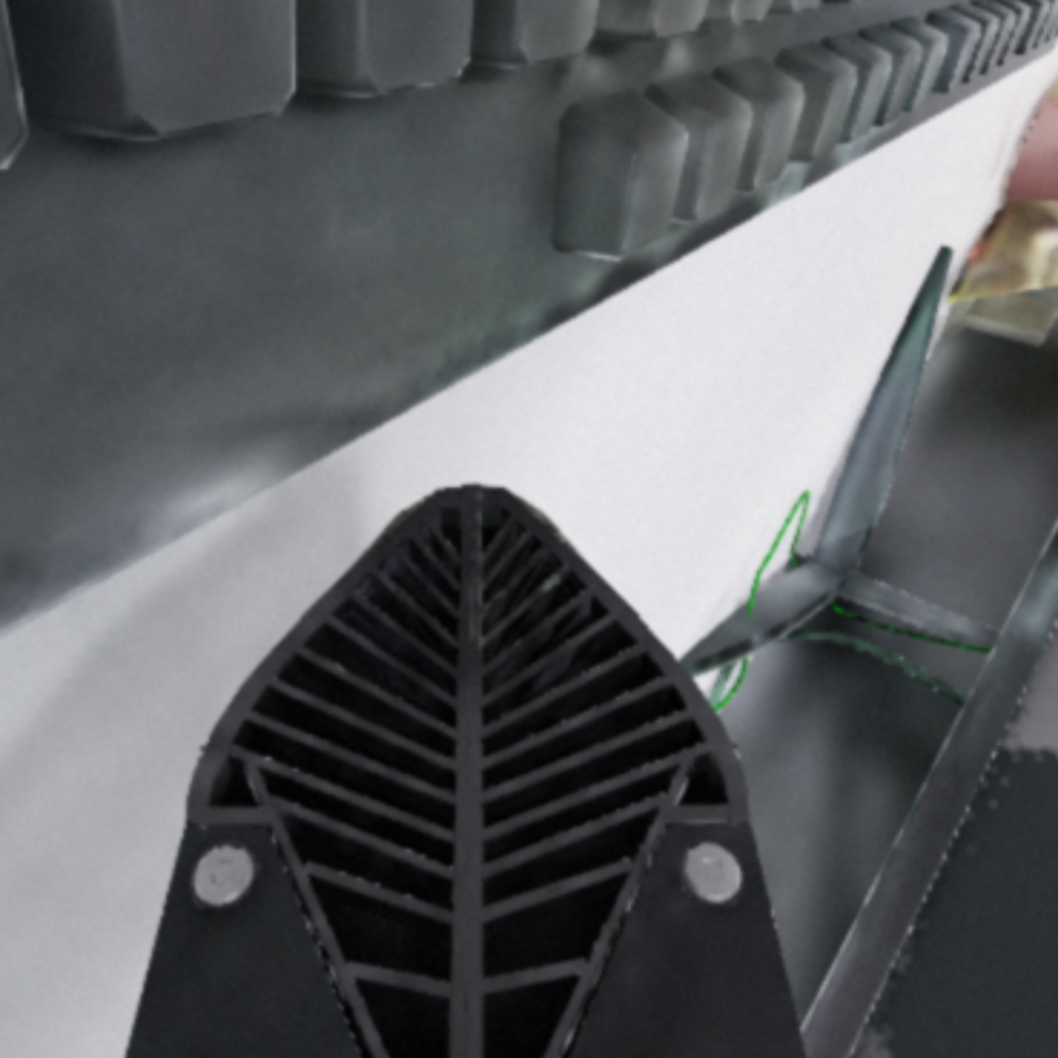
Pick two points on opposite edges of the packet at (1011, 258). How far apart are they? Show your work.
True span ≈ 5.2 cm
Edge pixels: (980, 238), (1053, 286)
Span in the image = √((1053 - 980)² + (286 - 238)²) = 87 px
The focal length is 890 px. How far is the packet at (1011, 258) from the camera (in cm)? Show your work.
Distance from the camera = focal length × true span / span in the image = 890 × 5.2 / 87 = 53.2 cm
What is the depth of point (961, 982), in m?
0.323
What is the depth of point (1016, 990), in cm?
31.9
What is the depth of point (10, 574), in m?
0.068
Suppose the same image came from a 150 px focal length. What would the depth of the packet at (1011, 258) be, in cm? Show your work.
Distance from the camera = focal length × true span / span in the image = 150 × 5.2 / 87 = 9.0 cm
